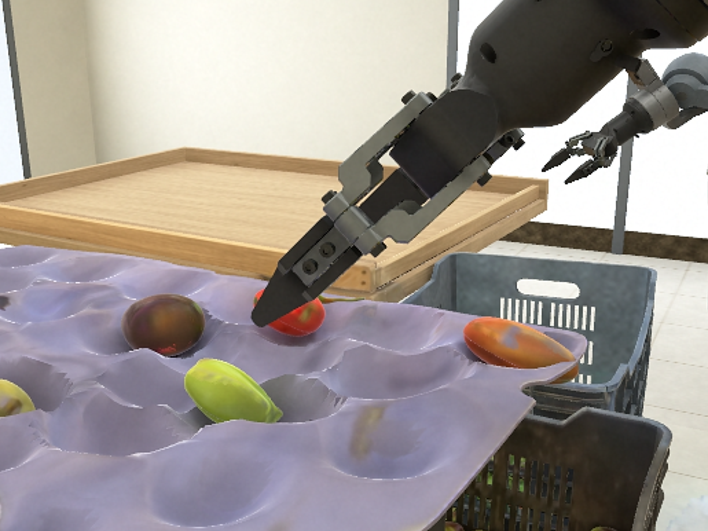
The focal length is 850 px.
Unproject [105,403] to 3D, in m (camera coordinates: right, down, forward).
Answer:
(-0.123, 0.068, 0.415)

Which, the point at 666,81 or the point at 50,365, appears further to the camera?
the point at 666,81

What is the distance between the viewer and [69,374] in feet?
1.451

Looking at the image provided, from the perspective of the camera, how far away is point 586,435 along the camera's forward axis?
40.13 inches

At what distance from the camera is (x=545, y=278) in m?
1.643

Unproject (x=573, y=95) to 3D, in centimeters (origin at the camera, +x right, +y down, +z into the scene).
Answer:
(7.8, -6.0, 30.9)

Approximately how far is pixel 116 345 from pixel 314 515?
0.819 ft

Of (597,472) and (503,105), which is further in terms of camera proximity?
(597,472)

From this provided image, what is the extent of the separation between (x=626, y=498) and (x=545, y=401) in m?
0.156

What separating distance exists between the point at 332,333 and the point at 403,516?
9.12 inches

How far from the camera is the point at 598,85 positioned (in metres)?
0.312

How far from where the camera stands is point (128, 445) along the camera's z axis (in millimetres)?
409

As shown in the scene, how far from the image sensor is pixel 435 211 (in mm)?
300

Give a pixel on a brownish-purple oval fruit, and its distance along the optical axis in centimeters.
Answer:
(150,321), 49.1 centimeters

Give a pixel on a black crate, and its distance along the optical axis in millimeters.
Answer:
(624, 469), 1008 millimeters

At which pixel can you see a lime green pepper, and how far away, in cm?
[244,399], 40.0 cm

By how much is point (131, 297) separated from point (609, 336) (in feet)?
4.025

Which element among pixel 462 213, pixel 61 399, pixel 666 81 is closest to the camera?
pixel 61 399

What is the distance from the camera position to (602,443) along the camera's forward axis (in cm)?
101.3

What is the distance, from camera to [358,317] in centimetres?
53.1
